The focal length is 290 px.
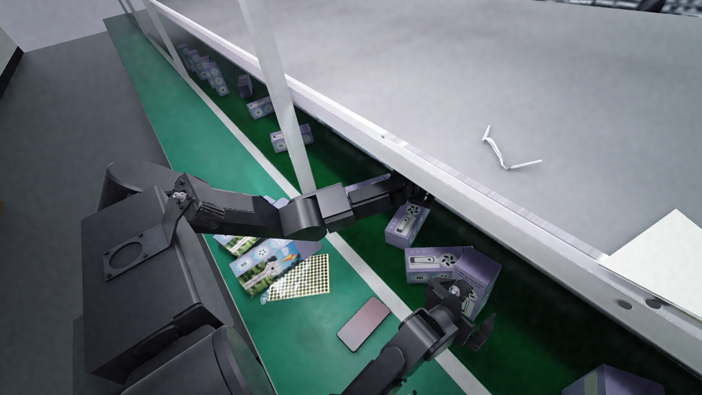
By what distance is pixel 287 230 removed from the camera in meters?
0.734

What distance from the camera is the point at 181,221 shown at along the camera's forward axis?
48.2 centimetres

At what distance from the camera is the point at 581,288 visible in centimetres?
32.8

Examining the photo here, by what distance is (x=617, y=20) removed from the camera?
71.4 cm

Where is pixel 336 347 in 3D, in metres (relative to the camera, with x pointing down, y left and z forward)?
(0.383, 0.036, 0.752)

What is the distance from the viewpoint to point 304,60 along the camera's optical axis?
2.611ft

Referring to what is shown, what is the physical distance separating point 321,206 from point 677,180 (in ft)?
2.025

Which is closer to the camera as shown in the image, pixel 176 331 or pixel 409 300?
pixel 176 331

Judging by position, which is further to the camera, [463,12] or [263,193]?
[263,193]

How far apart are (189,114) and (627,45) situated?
200.2 cm

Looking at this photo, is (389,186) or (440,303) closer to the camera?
(440,303)

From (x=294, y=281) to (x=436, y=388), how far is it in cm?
46.9

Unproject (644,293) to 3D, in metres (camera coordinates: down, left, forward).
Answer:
(0.089, -0.272, 0.273)

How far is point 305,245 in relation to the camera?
93.5cm

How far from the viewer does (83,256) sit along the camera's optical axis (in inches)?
15.22

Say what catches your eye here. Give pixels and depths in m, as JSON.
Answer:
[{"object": "lilac box", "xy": [212, 69], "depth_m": 1.858}, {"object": "phone", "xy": [362, 322], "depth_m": 0.779}, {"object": "white sheet", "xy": [666, 243], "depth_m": 0.293}, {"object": "yellow dotted sheet", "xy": [299, 284], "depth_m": 0.891}]

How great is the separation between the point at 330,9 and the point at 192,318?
1.194m

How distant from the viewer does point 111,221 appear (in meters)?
0.428
